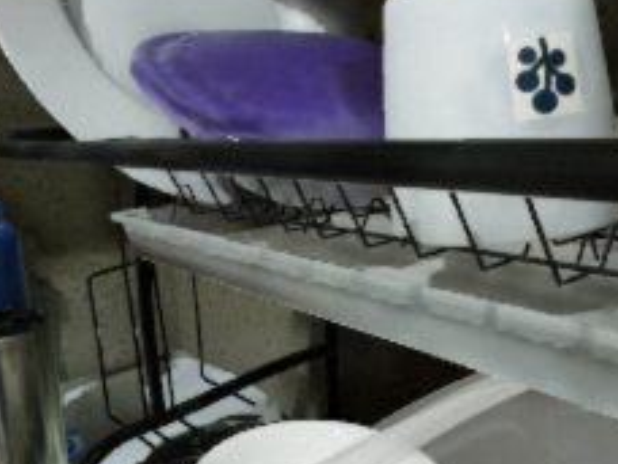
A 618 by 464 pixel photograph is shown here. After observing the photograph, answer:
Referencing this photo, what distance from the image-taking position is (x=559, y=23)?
218mm

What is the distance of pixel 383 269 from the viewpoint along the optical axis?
32.3cm

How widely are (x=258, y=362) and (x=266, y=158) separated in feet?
2.02

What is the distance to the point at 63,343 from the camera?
809 mm

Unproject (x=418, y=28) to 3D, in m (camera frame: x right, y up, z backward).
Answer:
(0.036, 0.070, -0.227)

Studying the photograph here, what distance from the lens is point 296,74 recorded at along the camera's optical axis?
32.9 centimetres

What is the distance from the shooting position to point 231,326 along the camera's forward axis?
0.79 m

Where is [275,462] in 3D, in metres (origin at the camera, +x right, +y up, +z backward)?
(-0.026, -0.150, -0.417)

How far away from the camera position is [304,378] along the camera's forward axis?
2.223ft

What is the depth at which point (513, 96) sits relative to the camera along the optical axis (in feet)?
0.70

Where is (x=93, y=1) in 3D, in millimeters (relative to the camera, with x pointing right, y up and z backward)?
(-127, 133, -358)

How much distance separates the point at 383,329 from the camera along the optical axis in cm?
23.2

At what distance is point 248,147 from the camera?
0.548 feet
